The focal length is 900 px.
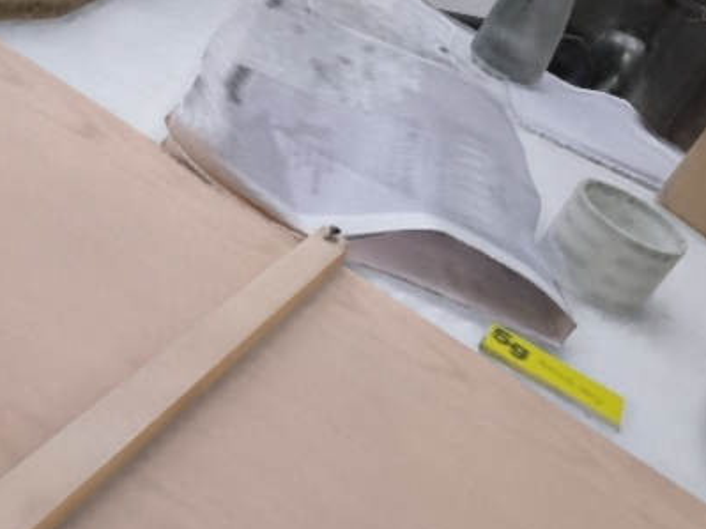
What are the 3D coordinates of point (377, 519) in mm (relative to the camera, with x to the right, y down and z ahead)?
(10, 103, 364)

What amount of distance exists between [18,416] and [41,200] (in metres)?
0.142

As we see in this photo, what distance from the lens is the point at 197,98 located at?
1.826 feet

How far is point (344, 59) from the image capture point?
74.7 centimetres

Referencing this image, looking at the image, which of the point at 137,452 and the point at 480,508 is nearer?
the point at 137,452

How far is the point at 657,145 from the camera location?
0.974 m

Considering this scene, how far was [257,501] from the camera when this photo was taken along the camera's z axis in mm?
343

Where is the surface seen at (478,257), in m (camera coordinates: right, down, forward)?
(0.082, -0.005, 0.594)

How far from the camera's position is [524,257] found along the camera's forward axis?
556 mm

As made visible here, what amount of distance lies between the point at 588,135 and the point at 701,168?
126 millimetres

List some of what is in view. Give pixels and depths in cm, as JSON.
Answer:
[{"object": "small yellow rectangular block", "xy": [556, 375], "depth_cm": 51.3}, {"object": "grey spray bottle", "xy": [522, 15], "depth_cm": 91.3}]

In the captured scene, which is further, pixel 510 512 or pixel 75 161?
pixel 75 161

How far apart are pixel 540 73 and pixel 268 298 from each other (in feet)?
2.024

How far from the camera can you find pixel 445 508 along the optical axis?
387 mm

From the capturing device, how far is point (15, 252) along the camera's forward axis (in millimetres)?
393

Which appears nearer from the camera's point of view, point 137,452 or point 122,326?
point 137,452

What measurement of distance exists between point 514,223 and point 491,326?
0.346ft

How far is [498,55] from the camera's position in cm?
93.2
